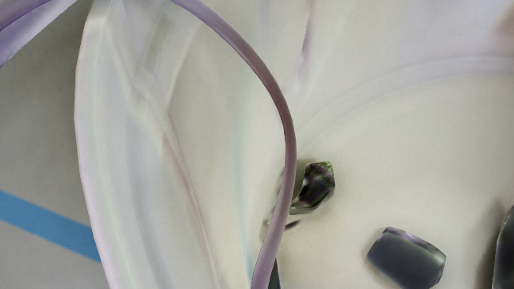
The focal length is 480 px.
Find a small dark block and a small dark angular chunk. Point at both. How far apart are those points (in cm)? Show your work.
Small dark block: pixel (396, 263), depth ≈ 12.9 cm
Small dark angular chunk: pixel (307, 199), depth ≈ 13.1 cm
Offset across the image ≈ 2.9 cm
Depth offset = 13.1 − 12.9 = 0.2 cm
Total distance = √(offset across the image² + depth offset²) = √(2.9² + 0.2²) = 2.9 cm
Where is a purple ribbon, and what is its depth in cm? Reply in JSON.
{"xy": [17, 15], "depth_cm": 6.0}
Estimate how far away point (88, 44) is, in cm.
6.0
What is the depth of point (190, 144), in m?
0.090
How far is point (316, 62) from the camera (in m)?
0.125
